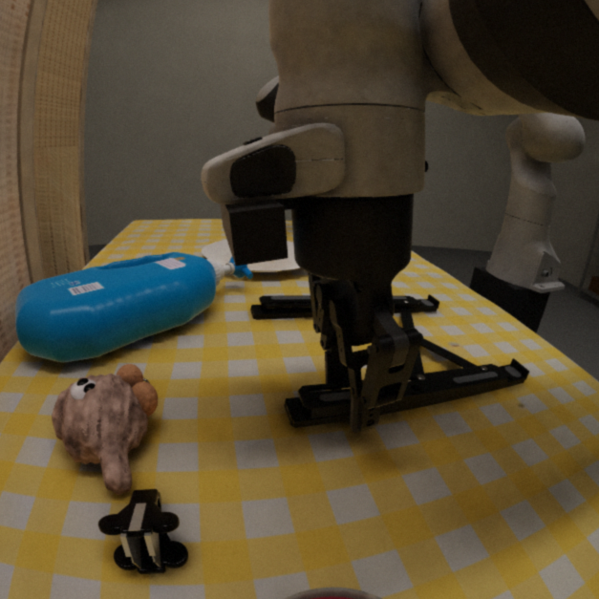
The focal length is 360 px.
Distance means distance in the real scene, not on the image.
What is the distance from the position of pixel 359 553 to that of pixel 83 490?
17.8cm

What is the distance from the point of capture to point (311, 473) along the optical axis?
22.2 cm

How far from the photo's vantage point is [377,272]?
19.3cm

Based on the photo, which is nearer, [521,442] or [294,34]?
[294,34]

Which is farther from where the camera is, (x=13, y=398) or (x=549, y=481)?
(x=13, y=398)

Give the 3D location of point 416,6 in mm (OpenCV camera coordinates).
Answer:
(61, -159, 139)

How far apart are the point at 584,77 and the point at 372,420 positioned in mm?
239

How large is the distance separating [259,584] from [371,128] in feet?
0.776

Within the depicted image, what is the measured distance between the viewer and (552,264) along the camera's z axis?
2.200 ft

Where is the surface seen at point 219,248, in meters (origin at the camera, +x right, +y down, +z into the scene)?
(-0.150, -0.095, 0.652)

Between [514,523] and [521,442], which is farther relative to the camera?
[521,442]

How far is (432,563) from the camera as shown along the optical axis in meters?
0.156

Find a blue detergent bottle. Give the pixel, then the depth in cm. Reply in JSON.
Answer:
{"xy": [147, 306], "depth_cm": 33.2}

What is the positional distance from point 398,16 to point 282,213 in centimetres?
11.8

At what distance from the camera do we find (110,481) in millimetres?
174

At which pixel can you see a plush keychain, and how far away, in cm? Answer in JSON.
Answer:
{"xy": [87, 430], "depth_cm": 18.2}

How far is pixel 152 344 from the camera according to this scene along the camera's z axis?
0.353m

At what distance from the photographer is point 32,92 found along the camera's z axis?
1.032 feet

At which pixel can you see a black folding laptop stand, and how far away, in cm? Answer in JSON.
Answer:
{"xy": [447, 385], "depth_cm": 29.8}

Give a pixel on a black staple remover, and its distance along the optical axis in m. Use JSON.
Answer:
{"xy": [141, 524], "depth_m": 0.135}

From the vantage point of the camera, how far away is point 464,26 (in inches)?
3.92
